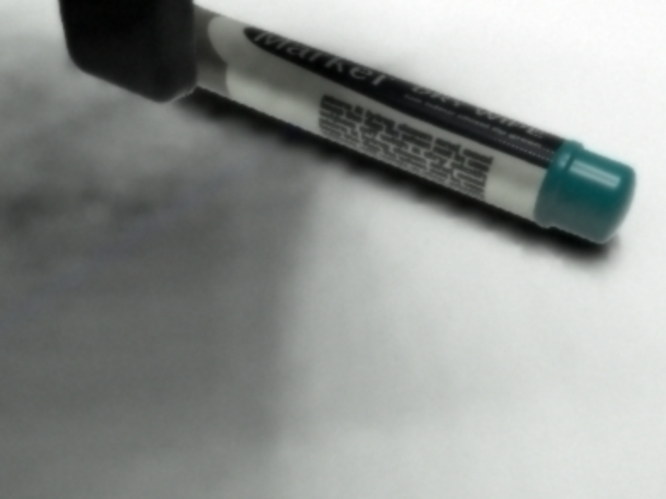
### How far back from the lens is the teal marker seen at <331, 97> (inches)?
5.5 inches.

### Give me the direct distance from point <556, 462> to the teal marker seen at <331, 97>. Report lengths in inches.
3.0 inches.

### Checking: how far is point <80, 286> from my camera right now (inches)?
4.5 inches.

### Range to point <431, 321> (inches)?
4.4 inches.

